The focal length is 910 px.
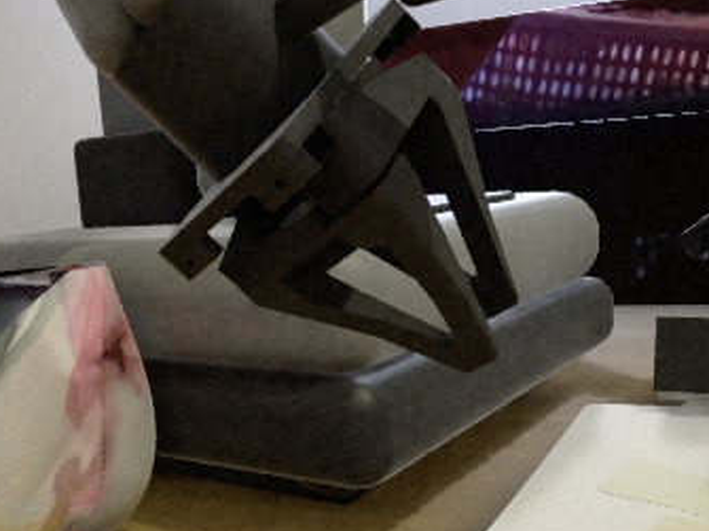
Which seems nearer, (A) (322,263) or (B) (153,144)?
(A) (322,263)

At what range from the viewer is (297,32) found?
0.26 m

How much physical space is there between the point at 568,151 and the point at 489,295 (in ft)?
3.56

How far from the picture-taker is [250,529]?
60.2 centimetres

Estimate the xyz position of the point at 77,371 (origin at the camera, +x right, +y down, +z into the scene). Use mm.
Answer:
(-163, 62, 520)

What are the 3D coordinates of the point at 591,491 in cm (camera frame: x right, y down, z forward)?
(15.6, 15.1, 61.4)

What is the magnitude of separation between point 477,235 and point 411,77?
0.185ft

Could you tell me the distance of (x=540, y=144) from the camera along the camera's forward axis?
1371mm

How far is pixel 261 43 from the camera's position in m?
0.26

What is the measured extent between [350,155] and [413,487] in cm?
46.8

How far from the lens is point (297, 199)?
0.30 m

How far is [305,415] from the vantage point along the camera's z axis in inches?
21.25

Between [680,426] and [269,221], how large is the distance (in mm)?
554

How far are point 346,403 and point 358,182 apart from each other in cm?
29.8

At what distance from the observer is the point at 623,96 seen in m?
1.32

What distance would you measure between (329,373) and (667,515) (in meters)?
0.22

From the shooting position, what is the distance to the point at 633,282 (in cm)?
137.2

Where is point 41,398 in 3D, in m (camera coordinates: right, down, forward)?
(-0.173, 0.074, 0.486)

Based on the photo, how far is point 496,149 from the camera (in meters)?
1.40
